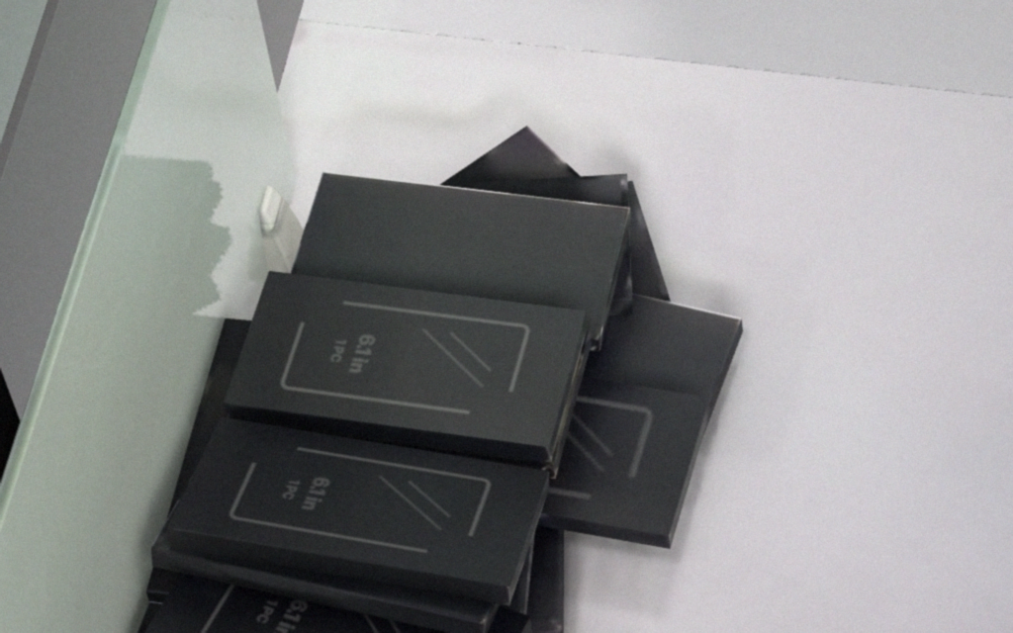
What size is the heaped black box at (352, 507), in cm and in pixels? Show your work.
Physical size ≈ 18.6 cm
Endpoints: (191, 479), (532, 539)
Size in the image = √((532 - 191)² + (539 - 479)²) = 346 px
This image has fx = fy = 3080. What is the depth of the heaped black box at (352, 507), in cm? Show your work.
Depth = focal length × physical size / size in the image = 3080 × 18.6 / 346 = 165.6 cm
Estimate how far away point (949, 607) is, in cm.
168.8
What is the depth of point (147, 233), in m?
1.593
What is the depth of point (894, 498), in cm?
173.1
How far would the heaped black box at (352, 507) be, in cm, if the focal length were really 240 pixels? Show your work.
Depth = focal length × physical size / size in the image = 240 × 18.6 / 346 = 12.9 cm
